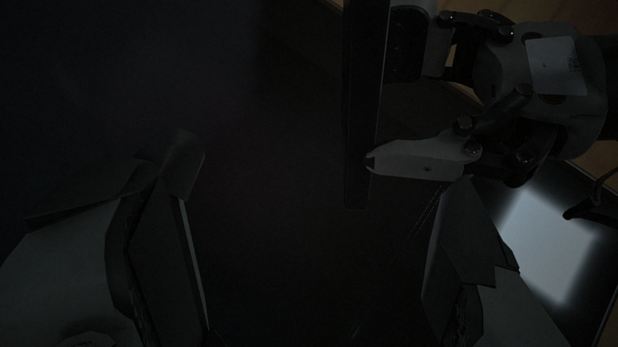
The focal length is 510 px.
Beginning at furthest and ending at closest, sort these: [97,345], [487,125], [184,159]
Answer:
[487,125], [184,159], [97,345]

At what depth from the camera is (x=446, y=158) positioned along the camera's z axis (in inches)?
9.63

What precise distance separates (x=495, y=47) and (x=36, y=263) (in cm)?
25.6

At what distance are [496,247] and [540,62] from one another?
19.8cm

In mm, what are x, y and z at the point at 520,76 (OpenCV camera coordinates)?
(108, -49, 258)

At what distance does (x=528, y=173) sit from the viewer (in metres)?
0.254

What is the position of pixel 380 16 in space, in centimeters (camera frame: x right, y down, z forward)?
(2.6, -5.7, 18.4)

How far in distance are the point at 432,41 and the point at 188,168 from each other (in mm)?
234

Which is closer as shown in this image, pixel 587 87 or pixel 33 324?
pixel 33 324

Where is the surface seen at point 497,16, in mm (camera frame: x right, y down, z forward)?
(110, -92, 295)

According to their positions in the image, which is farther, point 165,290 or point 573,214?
point 573,214

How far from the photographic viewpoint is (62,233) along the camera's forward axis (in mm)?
73

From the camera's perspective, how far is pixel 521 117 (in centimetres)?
26.3

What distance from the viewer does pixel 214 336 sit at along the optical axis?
116 mm

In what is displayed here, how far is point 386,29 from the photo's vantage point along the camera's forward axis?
0.624 ft

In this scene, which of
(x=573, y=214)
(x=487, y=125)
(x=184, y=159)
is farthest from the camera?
(x=573, y=214)

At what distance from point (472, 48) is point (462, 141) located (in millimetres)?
67

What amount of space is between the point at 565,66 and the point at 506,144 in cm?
4.8

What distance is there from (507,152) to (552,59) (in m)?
0.053

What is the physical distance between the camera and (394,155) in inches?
9.81

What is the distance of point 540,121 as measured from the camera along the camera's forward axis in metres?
0.249

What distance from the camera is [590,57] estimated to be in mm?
256

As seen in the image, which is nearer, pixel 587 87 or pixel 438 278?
pixel 438 278
